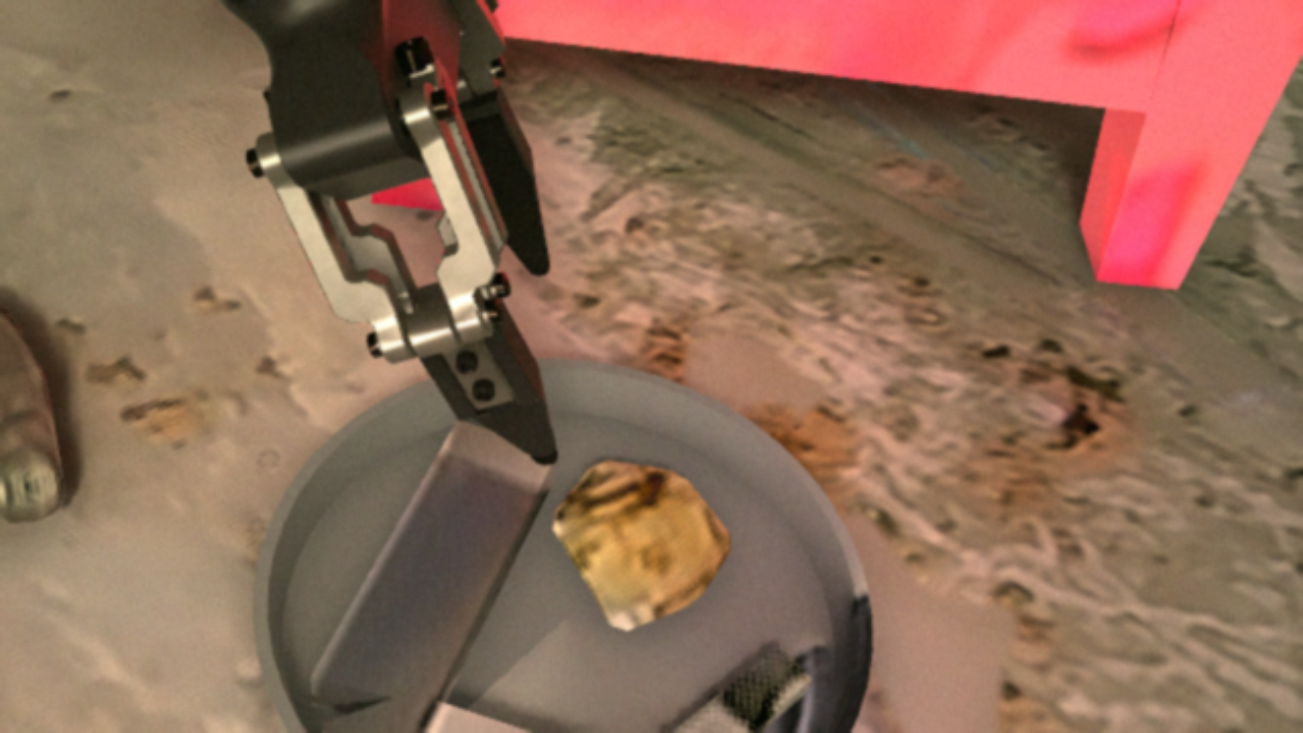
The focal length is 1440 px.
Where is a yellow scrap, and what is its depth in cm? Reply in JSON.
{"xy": [609, 530], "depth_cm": 43.9}
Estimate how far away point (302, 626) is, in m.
0.412
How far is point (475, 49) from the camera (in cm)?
35.9
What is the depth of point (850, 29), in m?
0.488
